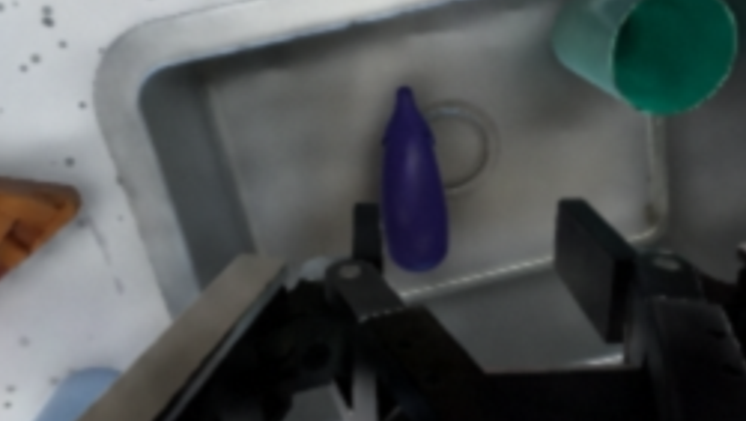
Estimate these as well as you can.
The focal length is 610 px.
Is the breadth of the purple eggplant seen at 410,192 smaller than 60 millimetres?
yes
What does the purple eggplant seen at 410,192 measure lengthwise? I need it in millimeters. Tell me briefly.
close to 76 millimetres
the depth at the purple eggplant seen at 410,192? I need it in millimeters. Tell me briefly.
268 millimetres from the camera.
